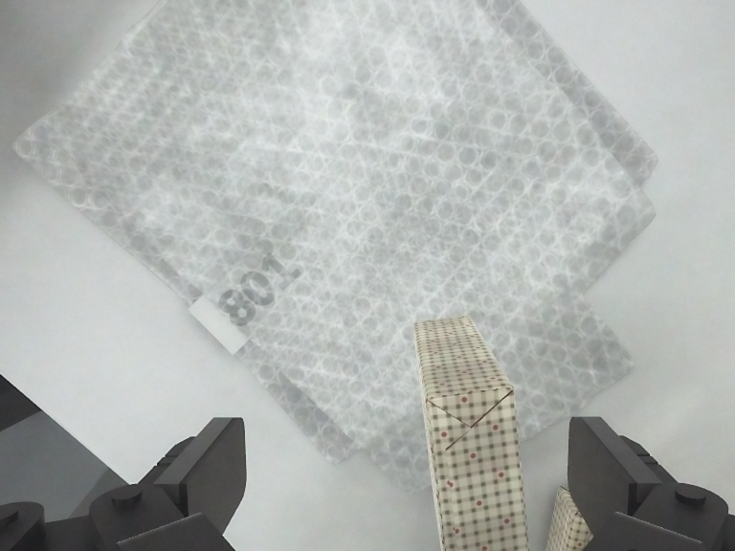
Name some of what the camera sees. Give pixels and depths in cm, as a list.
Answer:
- beige plaid box (483, 403): 18.1 cm

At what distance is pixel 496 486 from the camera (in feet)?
0.61

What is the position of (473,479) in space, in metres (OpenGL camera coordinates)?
(0.037, -0.071, -0.184)

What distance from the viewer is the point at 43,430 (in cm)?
116.5

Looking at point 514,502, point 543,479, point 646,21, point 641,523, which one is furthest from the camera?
point 543,479

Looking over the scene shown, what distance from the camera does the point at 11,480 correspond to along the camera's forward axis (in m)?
1.18

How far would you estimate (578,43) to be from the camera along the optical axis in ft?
0.89

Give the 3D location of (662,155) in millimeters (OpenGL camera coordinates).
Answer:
(155, 63, -273)

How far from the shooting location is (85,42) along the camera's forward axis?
0.29 meters

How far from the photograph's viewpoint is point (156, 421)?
0.31 m

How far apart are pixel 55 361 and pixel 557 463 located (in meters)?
0.29

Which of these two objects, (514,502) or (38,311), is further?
(38,311)

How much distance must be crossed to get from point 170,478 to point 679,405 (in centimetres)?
27.7

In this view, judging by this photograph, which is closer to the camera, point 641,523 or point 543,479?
point 641,523

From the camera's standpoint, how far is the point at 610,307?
11.16 inches

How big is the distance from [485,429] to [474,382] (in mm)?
17

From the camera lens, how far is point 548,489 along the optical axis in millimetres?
297

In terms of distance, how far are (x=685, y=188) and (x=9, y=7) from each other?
1.209 feet
